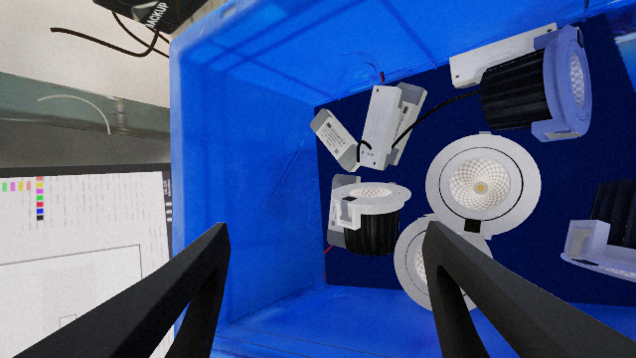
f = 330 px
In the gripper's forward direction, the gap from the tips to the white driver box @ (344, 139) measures 11.2 in.
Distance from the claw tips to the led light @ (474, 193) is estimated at 8.9 in.
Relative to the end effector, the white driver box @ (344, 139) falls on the right.
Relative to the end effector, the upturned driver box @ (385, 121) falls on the right.
